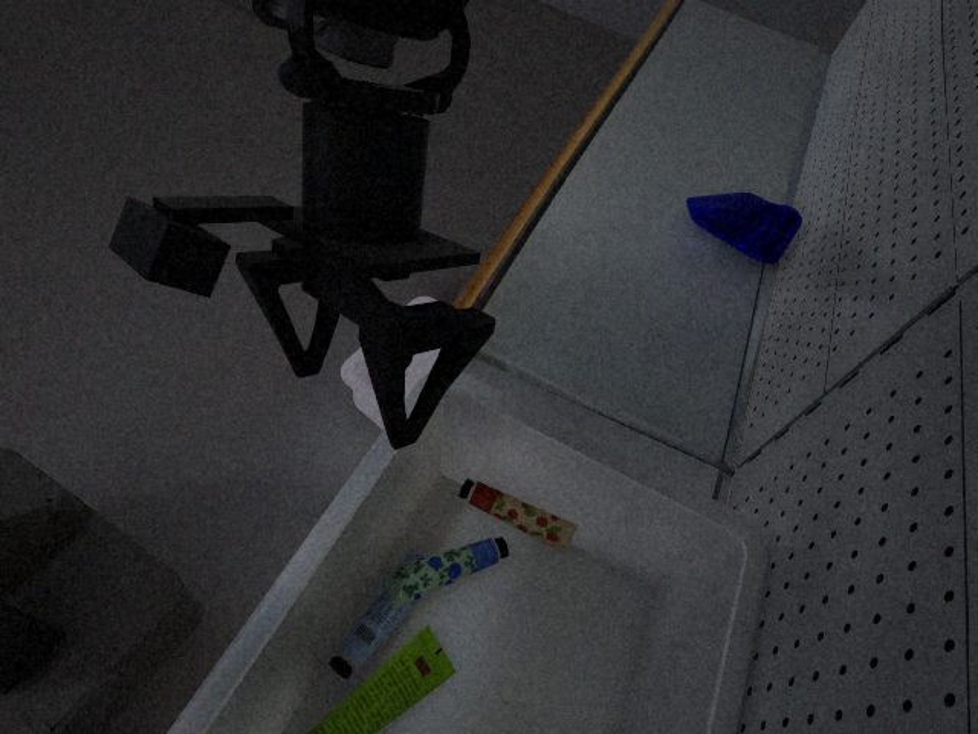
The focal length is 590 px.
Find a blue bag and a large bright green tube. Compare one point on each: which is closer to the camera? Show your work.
Blue bag: at (712, 213), depth ≈ 85.6 cm
Large bright green tube: at (398, 675), depth ≈ 47.8 cm
Depths: 47.8 < 85.6
Answer: large bright green tube
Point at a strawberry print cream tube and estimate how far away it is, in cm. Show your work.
Position in the image: (518, 513)
Edge pixels: (470, 489), (571, 539)
Apparent size = √((571 − 470)² + (539 − 489)²) = 113 px
Actual size ≈ 10.9 cm
Distance = focal length × actual size / apparent size = 590 × 10.9 / 113 = 56.9 cm
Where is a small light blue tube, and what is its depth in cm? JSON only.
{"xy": [362, 644], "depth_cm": 48.4}
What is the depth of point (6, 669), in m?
1.027
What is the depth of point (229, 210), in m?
0.232
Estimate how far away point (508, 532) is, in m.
0.581
